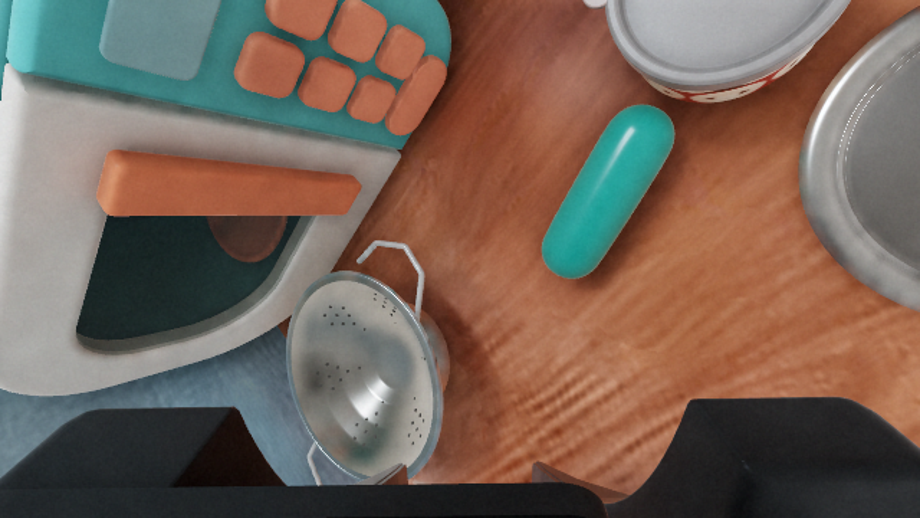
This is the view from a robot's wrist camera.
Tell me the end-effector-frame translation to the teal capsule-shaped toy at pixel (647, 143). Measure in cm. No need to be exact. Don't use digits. Right by six centimetres, up by eleven centimetres and forward by four centimetres
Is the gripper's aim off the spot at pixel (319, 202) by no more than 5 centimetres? Nope
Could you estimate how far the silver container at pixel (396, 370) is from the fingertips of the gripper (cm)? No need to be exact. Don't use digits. Ten centimetres
